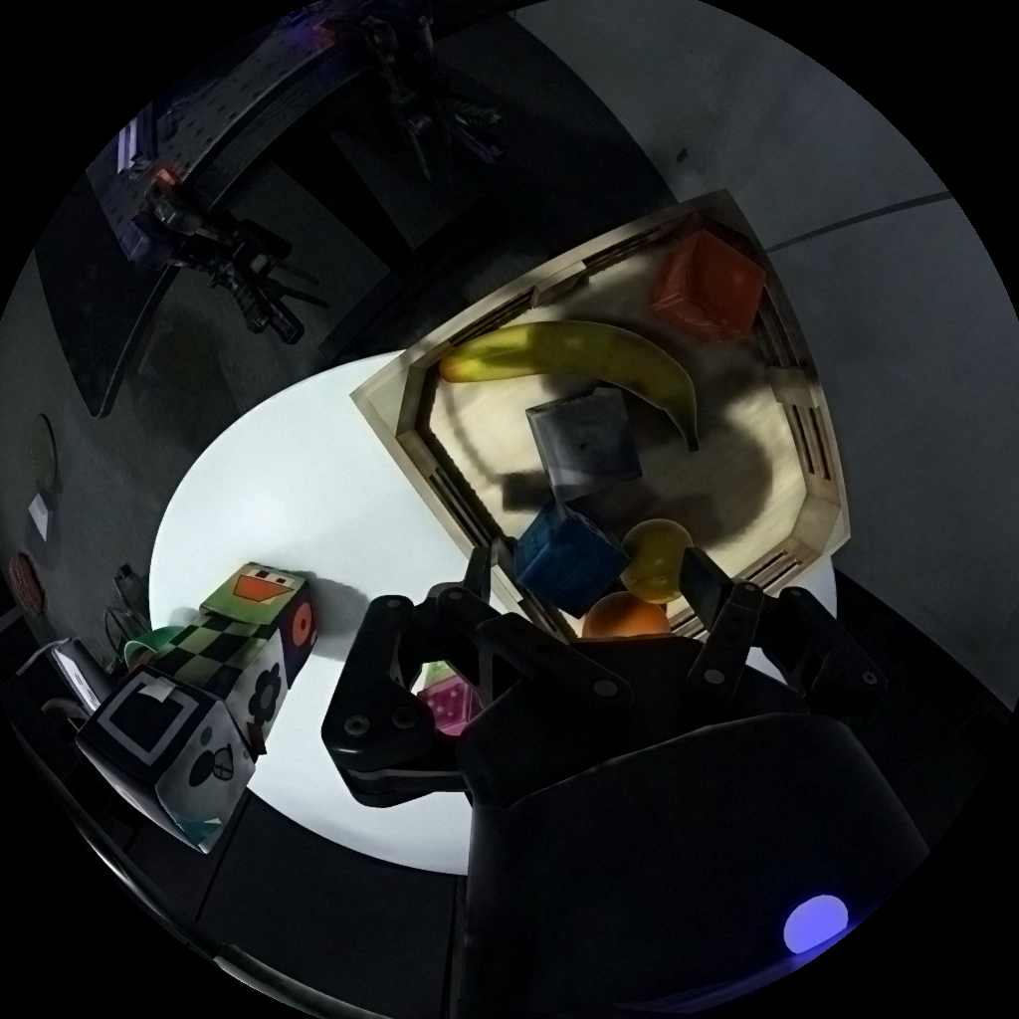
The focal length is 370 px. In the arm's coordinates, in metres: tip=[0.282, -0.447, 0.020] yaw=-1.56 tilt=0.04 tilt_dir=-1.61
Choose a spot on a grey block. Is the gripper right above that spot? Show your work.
Grey block: at (578, 425)
Spot straight below the gripper: (554, 492)
Offset right in the image ≈ 0.006 m
Offset up in the image ≈ 0.054 m
Image right, in the arm's axes = (cos(yaw), sin(yaw)) = (cos(-1.56), sin(-1.56)) = (0.011, -1.000)
Image up, in the arm's axes = (-sin(yaw), cos(yaw)) = (1.000, 0.011)
Move = offset right × image right + offset up × image up = 0.006 × (0.011, -1.000) + 0.054 × (1.000, 0.011) = (0.054, -0.005) m
New position = tip + move = (0.282, -0.447) + (0.054, -0.005) = (0.336, -0.452) m
Length of the move = √(0.054² + (-0.005)²) = 0.054 m
Lined up (within 0.02 m)? 0.054 ≥ 0.02, so no
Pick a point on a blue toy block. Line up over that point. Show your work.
Blue toy block: at (576, 573)
Spot straight below the gripper: (554, 492)
Offset right in the image ≈ 0.010 m
Offset up in the image ≈ -0.038 m
Image right, in the arm's axes = (cos(yaw), sin(yaw)) = (cos(-1.56), sin(-1.56)) = (0.011, -1.000)
Image up, in the arm's axes = (-sin(yaw), cos(yaw)) = (1.000, 0.011)
Move = offset right × image right + offset up × image up = 0.010 × (0.011, -1.000) + (-0.038) × (1.000, 0.011) = (-0.038, -0.010) m
New position = tip + move = (0.282, -0.447) + (-0.038, -0.010) = (0.244, -0.457) m
Length of the move = √((-0.038)² + (-0.010)²) = 0.039 m
Already lined up (within 0.02 m)? 0.039 ≥ 0.02, so no
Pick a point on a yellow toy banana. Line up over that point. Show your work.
Yellow toy banana: at (646, 370)
Spot straight below the gripper: (554, 492)
Offset right in the image ≈ 0.050 m
Offset up in the image ≈ 0.087 m
Image right, in the arm's axes = (cos(yaw), sin(yaw)) = (cos(-1.56), sin(-1.56)) = (0.011, -1.000)
Image up, in the arm's axes = (-sin(yaw), cos(yaw)) = (1.000, 0.011)
Move = offset right × image right + offset up × image up = 0.050 × (0.011, -1.000) + 0.087 × (1.000, 0.011) = (0.088, -0.049) m
New position = tip + move = (0.282, -0.447) + (0.088, -0.049) = (0.370, -0.496) m
Length of the move = √(0.088² + (-0.049)²) = 0.101 m
Already lined up (within 0.02 m)? 0.101 ≥ 0.02, so no
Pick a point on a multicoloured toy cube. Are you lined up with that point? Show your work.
Multicoloured toy cube: at (256, 587)
Spot straight below the gripper: (554, 492)
Offset right in the image ≈ -0.242 m
Offset up in the image ≈ -0.068 m
Image right, in the arm's axes = (cos(yaw), sin(yaw)) = (cos(-1.56), sin(-1.56)) = (0.011, -1.000)
Image up, in the arm's axes = (-sin(yaw), cos(yaw)) = (1.000, 0.011)
Move = offset right × image right + offset up × image up = -0.242 × (0.011, -1.000) + (-0.068) × (1.000, 0.011) = (-0.071, 0.241) m
New position = tip + move = (0.282, -0.447) + (-0.071, 0.241) = (0.211, -0.206) m
Length of the move = √((-0.071)² + 0.241²) = 0.251 m
Lined up (within 0.02 m)? 0.251 ≥ 0.02, so no
